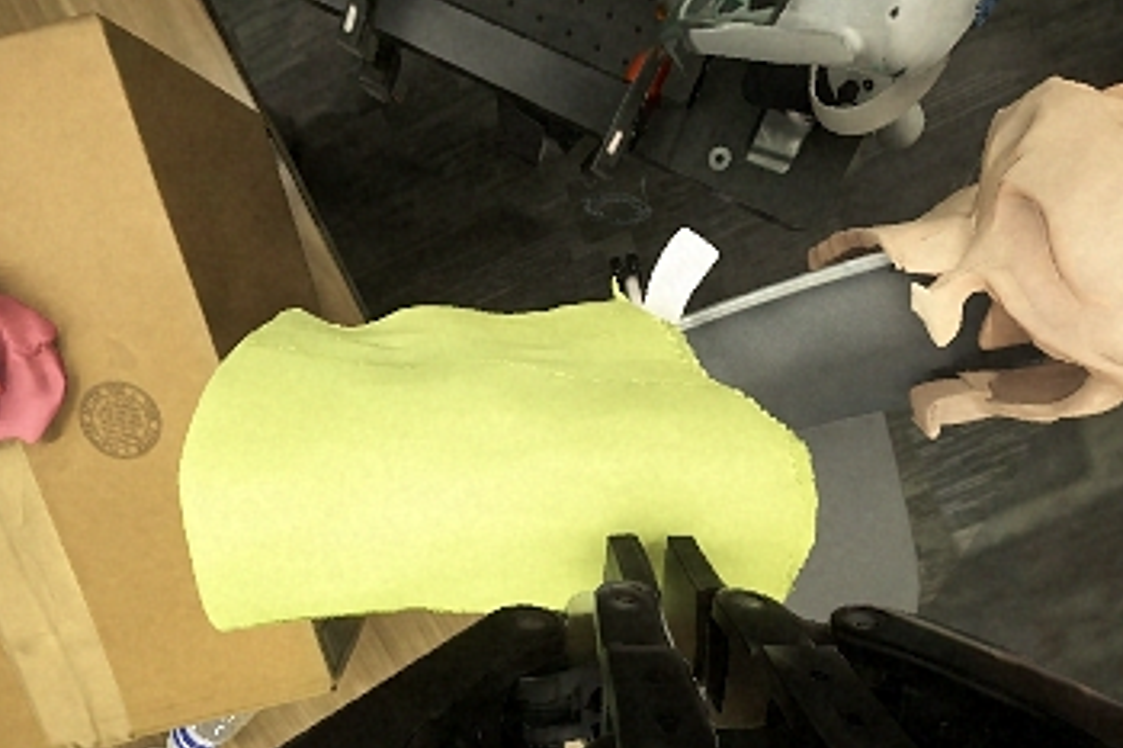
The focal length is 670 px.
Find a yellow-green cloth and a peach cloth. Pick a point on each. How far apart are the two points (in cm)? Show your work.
Yellow-green cloth: at (274, 502), depth ≈ 15.5 cm
Peach cloth: at (1079, 271), depth ≈ 29.7 cm
Difference in the image plane ≈ 31.5 cm
Depth difference = 29.7 - 15.5 = 14.2 cm
Straight-line distance = sqrt(difference in the image plane^2 + depth difference^2) = sqrt(31.5^2 + 14.2^2) = 34.6 cm
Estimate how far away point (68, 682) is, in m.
0.49
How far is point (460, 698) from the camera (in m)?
0.10
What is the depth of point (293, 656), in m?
0.49
